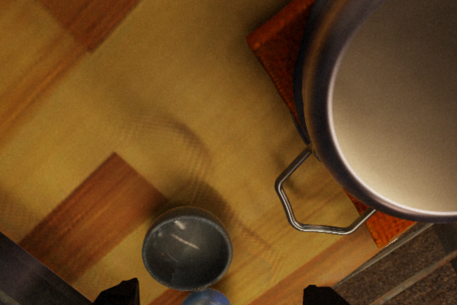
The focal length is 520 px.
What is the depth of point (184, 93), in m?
0.191
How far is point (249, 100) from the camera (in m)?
0.191
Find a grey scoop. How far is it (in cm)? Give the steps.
Location: (181, 236)
Edge pixels: (143, 263), (231, 263)
Size in pixels = 231 - 143 = 88 px
True size ≈ 3.4 cm
Depth = focal length * true size / size in pixels = 520 * 3.4 / 88 = 20.1 cm
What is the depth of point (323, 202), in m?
0.208
